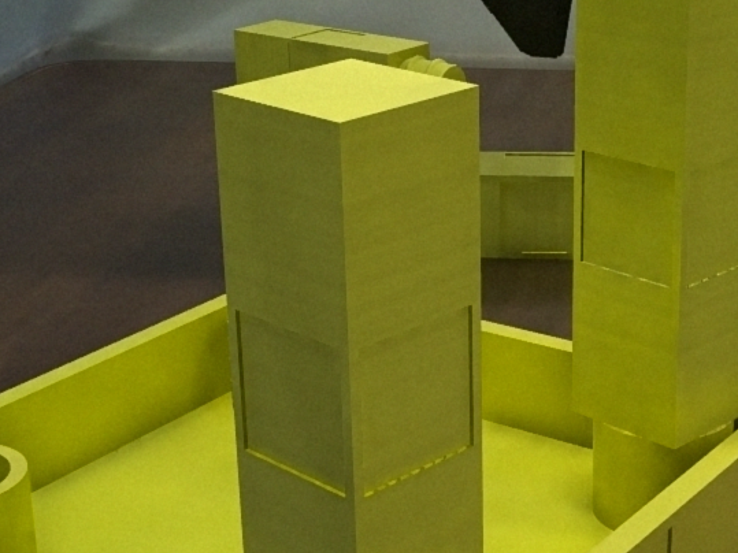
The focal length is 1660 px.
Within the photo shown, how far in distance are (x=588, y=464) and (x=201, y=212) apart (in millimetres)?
261

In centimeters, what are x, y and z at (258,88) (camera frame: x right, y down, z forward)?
(-1.8, -3.0, 26.4)

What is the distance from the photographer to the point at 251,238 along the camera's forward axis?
0.873ft

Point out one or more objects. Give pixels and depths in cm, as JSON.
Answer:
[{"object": "yellow table leg", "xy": [693, 375], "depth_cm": 35.9}]

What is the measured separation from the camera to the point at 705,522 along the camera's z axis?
34.8 centimetres

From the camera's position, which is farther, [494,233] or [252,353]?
[494,233]

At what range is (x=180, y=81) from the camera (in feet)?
2.765

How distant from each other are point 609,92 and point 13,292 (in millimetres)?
272

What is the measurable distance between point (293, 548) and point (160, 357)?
0.536 ft

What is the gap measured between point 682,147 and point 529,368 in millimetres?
102

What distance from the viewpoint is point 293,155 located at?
25.3 centimetres

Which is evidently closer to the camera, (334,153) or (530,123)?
(334,153)

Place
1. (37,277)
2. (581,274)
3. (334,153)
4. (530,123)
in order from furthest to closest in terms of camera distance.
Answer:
1. (530,123)
2. (37,277)
3. (581,274)
4. (334,153)

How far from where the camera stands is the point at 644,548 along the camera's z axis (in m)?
0.326

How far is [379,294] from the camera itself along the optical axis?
0.844 ft

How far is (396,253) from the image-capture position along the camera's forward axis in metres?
0.258

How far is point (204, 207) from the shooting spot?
640 mm

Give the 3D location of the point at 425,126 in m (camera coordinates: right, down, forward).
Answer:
(0.009, -0.023, 0.256)
